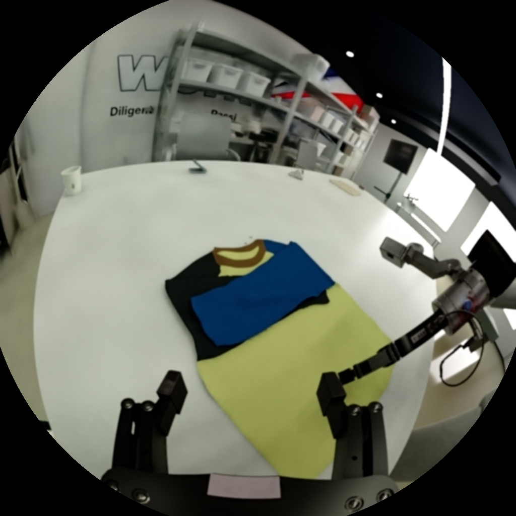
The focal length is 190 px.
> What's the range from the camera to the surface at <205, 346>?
About 23.4 centimeters.
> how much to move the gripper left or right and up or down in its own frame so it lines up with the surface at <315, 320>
Right by 11.2 centimeters and down by 10.4 centimeters.
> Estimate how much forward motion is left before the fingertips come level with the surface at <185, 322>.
About 15.5 centimeters.
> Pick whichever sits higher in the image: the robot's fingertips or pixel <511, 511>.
The robot's fingertips.
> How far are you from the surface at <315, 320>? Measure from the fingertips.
About 27.9 centimeters.
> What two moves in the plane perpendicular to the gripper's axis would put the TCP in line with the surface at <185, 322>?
Left by 9.9 centimeters and down by 6.0 centimeters.
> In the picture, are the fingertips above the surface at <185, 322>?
No.
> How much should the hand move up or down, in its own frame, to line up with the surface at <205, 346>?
Down by 9.0 centimeters.
